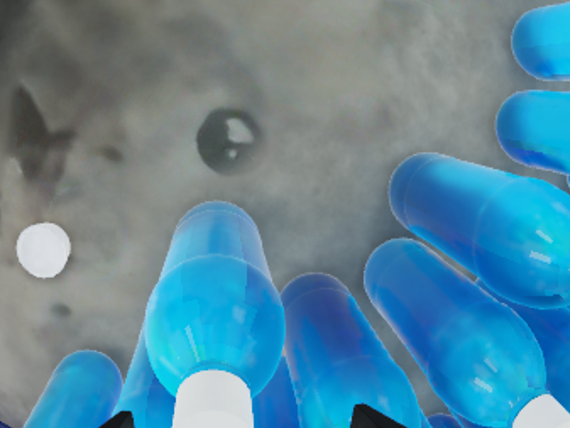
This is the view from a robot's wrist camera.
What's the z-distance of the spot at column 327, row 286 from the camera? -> 36.3 centimetres
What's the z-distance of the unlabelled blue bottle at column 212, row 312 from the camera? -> 18.1 centimetres
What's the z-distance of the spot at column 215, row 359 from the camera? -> 16.8 centimetres
